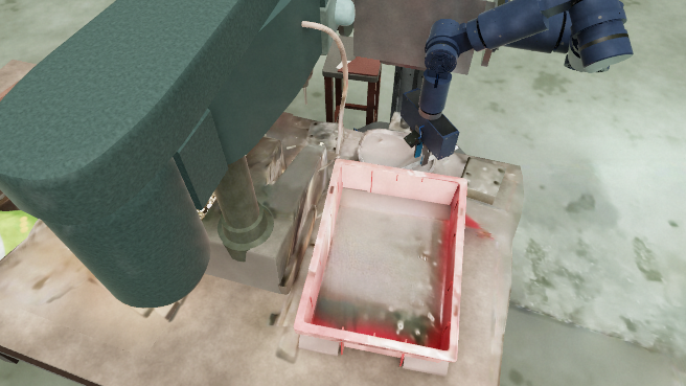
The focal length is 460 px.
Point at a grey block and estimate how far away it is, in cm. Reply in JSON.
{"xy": [476, 176], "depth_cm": 115.4}
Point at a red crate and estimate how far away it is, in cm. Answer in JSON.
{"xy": [411, 308], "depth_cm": 94.0}
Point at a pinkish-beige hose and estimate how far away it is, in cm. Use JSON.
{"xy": [345, 93], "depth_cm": 94.4}
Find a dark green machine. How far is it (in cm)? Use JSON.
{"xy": [116, 187], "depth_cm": 41.7}
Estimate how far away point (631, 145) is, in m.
2.40
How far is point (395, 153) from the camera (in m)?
1.19
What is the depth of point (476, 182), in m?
1.14
